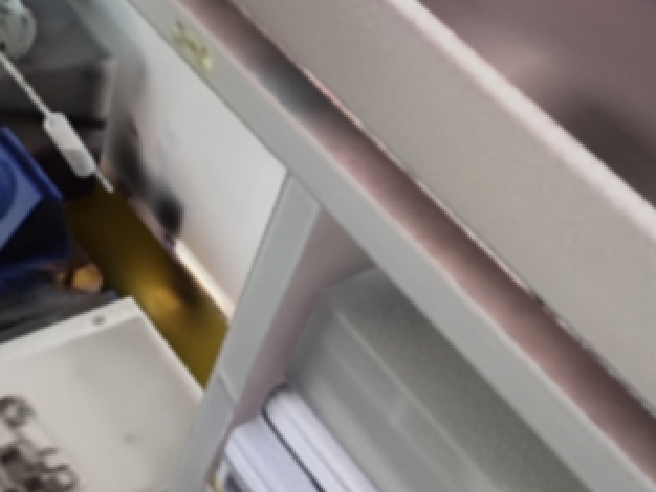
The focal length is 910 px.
[request] How far away from the viewer does the point at column 613, row 304 sit? Round it.
[reply] Roughly 8 in.
[request] Quick sanity check: the point at column 510, row 246 more than 3 in out from the camera? Return a boolean.
[reply] True
[request] The point at column 5, row 19 — depth? Round it.
[reply] About 22 in from the camera.
[request] I'd like to know the distance between the point at column 480, row 195 and the point at column 5, row 19. Round it.
[reply] Roughly 17 in in a straight line.
[request] Work out whether the point at column 480, row 195 or the point at column 277, row 403 is the more distant one.
[reply] Looks like the point at column 277, row 403.
